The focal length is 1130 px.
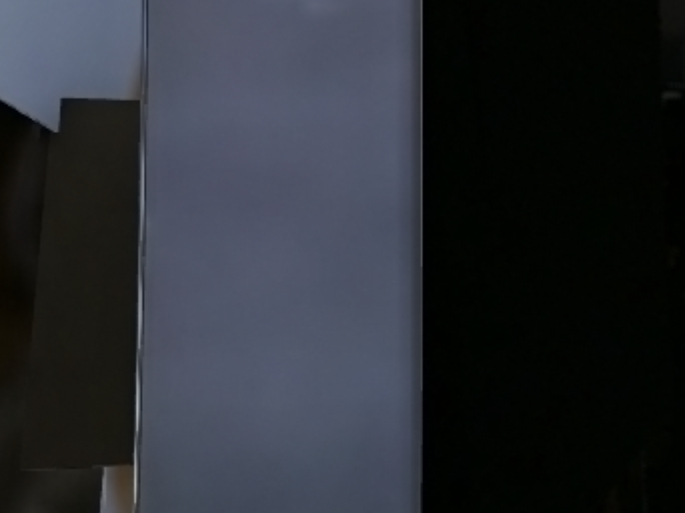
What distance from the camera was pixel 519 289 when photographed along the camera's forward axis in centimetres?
40.8

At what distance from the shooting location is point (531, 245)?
40.4 centimetres

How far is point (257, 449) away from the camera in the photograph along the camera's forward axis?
0.123 metres

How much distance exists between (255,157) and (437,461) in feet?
1.039

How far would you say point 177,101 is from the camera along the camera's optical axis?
0.126m

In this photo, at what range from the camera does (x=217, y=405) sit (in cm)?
12.3

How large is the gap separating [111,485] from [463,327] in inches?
8.09

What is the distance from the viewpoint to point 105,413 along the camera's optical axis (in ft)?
0.676

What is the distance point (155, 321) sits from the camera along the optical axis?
4.91 inches

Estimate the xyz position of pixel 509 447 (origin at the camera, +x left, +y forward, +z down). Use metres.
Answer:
(-0.062, 0.416, 0.071)

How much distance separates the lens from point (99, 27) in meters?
0.238

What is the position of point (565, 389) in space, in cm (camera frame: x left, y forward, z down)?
(-8.2, 40.7, 4.9)

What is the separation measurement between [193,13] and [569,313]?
0.298 meters

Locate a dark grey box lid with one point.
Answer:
(273,55)
